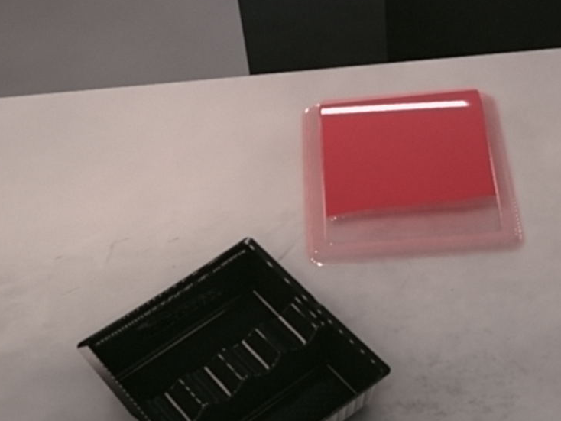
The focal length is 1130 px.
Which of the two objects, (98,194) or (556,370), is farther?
(98,194)

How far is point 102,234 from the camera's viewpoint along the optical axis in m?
0.875

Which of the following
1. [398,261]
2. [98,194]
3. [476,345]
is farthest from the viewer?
[98,194]

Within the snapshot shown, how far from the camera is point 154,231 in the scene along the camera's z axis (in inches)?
34.32

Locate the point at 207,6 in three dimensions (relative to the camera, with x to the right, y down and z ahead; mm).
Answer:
(-147, -411, 2285)

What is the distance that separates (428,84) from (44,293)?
362mm

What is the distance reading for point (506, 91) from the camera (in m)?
0.939

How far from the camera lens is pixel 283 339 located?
756 mm

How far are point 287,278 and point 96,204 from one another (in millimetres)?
200

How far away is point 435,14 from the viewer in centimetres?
126.3

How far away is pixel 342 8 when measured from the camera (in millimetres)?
1087

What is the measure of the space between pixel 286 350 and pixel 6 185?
1.017ft

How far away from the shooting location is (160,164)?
92.2 centimetres

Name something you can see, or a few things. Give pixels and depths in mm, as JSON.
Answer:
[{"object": "black plastic container", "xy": [211, 354], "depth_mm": 787}, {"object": "red rectangular slab", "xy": [385, 168], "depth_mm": 855}]

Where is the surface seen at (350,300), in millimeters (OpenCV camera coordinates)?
(50, 65, 807)

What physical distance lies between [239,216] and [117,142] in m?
0.140

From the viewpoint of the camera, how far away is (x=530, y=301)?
2.594 feet

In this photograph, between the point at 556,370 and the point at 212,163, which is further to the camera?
the point at 212,163
